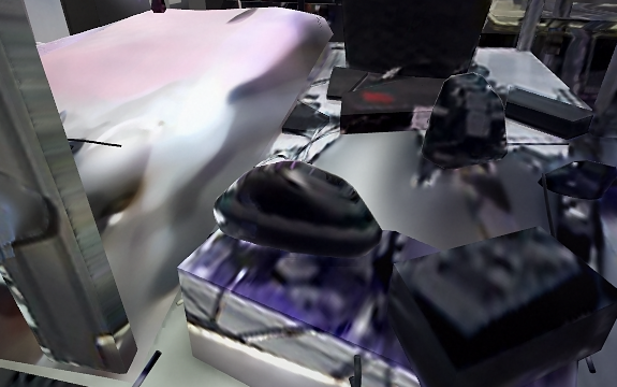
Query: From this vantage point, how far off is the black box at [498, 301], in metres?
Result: Around 0.257 meters.
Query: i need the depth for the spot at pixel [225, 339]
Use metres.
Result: Around 0.358 meters.
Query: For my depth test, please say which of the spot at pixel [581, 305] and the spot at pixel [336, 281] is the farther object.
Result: The spot at pixel [336, 281].
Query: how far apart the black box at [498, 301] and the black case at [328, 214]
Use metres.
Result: Around 0.119 meters.
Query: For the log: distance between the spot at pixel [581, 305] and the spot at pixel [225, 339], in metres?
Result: Around 0.257 meters.
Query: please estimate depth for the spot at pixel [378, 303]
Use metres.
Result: Around 0.317 meters.
